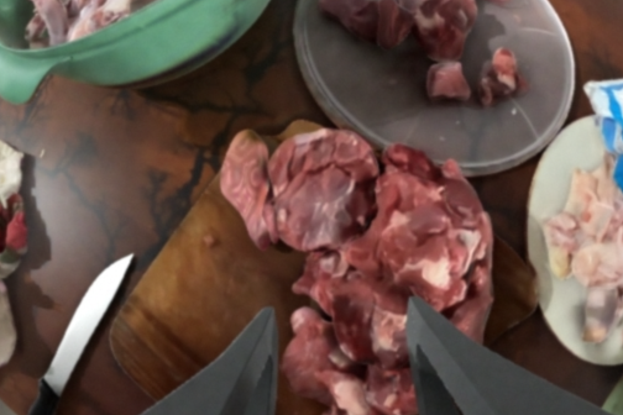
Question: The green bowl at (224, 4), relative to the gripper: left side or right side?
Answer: Left

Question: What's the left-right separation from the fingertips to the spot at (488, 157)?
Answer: Right by 131 millimeters

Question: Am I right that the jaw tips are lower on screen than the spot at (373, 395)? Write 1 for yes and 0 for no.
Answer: 0

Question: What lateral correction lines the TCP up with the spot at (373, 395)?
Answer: Right by 24 millimeters

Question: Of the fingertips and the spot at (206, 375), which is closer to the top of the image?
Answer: The fingertips

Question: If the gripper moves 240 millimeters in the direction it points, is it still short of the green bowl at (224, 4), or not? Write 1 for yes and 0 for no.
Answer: 0

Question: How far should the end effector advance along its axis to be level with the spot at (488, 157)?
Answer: About 186 millimeters

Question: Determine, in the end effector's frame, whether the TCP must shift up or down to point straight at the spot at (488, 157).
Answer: Down

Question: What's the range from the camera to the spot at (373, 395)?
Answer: About 210 millimeters

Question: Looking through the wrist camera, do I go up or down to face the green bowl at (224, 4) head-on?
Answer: Up

